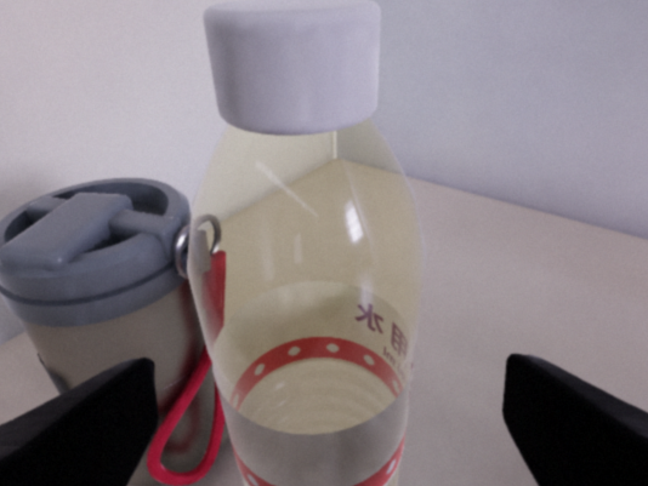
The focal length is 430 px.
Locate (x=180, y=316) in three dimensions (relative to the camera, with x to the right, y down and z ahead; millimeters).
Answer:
(-61, 31, 184)

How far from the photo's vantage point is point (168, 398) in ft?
0.640

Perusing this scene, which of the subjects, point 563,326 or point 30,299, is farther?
point 563,326

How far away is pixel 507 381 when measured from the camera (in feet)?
0.392

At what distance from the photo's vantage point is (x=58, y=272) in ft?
0.487

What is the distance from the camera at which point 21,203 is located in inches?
11.78

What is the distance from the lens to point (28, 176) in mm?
298

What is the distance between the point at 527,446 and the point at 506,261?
294 mm

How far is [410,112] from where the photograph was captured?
49.1cm

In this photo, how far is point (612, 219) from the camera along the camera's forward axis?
1.352 ft

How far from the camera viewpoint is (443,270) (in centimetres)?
37.1

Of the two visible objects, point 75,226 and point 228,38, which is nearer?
point 228,38

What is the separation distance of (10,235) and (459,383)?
25.0cm

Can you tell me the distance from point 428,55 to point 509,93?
0.304 ft

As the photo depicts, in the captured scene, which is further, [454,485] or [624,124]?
[624,124]

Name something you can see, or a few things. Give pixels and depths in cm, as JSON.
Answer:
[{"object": "water bottle", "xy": [290, 201], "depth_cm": 7.5}]

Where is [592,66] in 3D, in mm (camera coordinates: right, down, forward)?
(231, -152, 366)

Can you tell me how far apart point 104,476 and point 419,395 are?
0.206 metres
